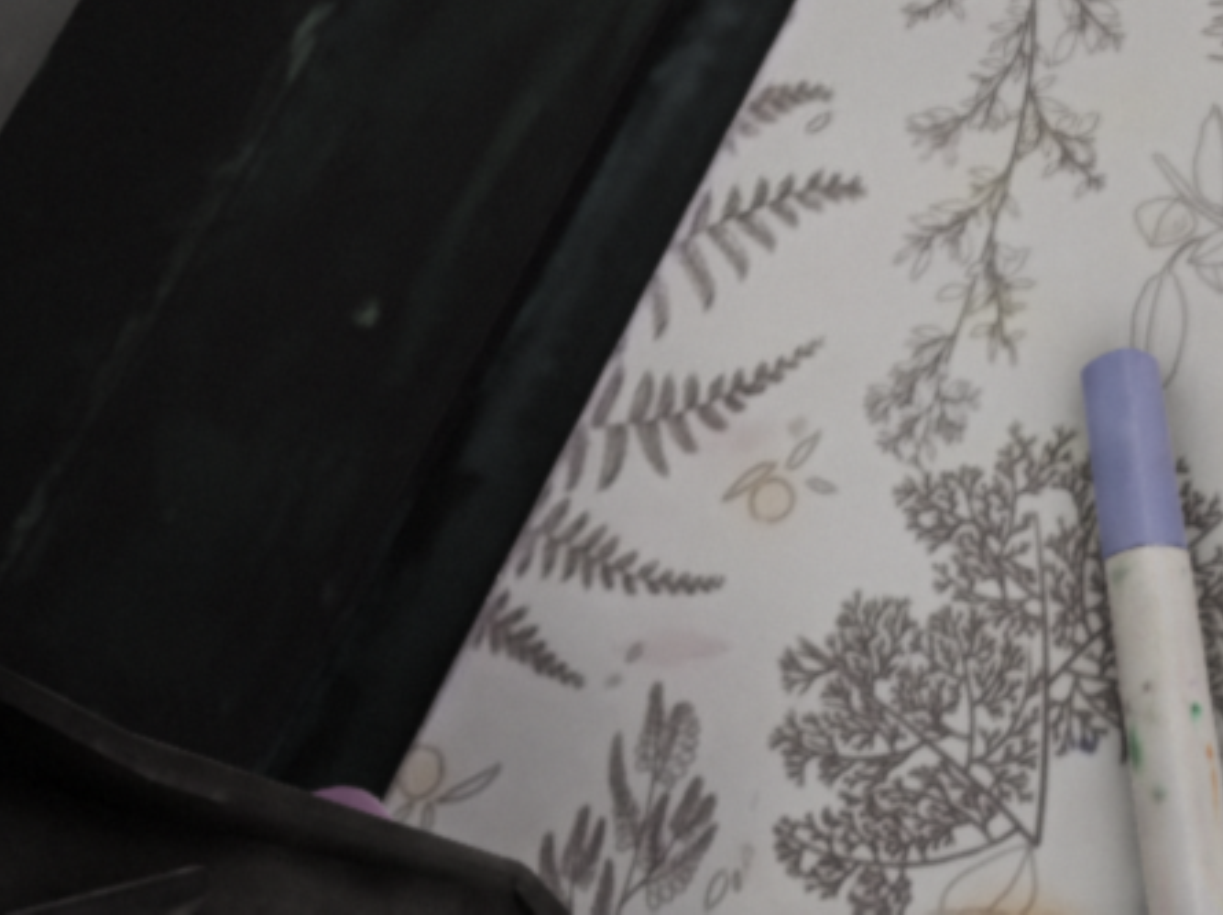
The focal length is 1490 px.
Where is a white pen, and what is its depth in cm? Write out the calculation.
Location: (1183, 847)
Edge pixels: (1126, 738), (1214, 726)
Size in the image = sqrt((1214 - 1126)^2 + (738 - 726)^2) = 89 px
Physical size ≈ 1.2 cm
Depth = focal length * physical size / size in the image = 1490 * 1.2 / 89 = 20.1 cm
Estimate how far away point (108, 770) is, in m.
0.110
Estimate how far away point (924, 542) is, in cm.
23.6
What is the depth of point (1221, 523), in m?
0.227
